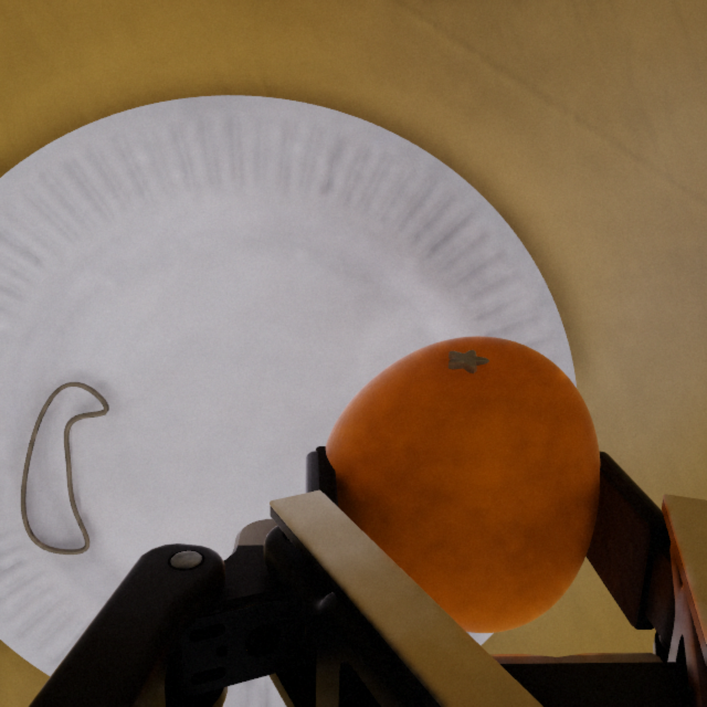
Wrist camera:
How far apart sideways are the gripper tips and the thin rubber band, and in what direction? Left: 4.7 inches.
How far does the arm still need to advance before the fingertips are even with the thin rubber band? 3.0 inches.
